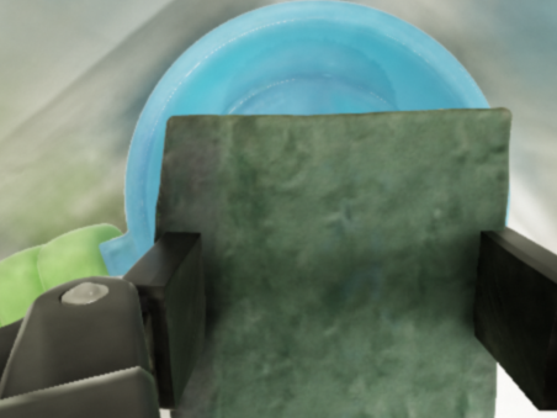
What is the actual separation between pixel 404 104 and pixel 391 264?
89 mm

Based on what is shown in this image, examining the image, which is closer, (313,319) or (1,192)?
(313,319)

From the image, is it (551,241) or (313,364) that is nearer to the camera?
(313,364)

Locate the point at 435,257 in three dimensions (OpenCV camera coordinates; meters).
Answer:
(0.032, 0.010, 0.079)

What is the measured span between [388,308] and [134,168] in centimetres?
8.7

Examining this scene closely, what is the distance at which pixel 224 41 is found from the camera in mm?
119

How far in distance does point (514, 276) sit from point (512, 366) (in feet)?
0.05

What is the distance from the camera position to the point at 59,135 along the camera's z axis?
14.3cm

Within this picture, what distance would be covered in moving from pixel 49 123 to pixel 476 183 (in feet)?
0.44

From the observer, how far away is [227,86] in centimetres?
14.4

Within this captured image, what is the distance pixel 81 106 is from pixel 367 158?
110 millimetres

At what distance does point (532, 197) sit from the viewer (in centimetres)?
15.3

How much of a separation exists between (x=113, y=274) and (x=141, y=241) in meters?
0.01

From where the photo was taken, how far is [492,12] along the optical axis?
0.12 metres

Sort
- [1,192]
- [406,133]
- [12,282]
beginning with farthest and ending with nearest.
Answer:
1. [1,192]
2. [12,282]
3. [406,133]

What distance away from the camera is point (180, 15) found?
136 millimetres

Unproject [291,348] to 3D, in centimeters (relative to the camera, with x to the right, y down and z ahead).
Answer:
(0.3, 2.9, 8.0)

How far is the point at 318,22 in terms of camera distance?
117 mm

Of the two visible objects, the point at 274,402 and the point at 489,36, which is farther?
the point at 489,36

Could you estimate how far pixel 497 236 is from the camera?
76mm

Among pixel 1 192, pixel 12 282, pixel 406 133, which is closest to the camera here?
pixel 406 133

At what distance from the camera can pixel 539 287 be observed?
0.06 metres

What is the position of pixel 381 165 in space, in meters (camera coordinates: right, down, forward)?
(0.020, -0.008, 0.077)
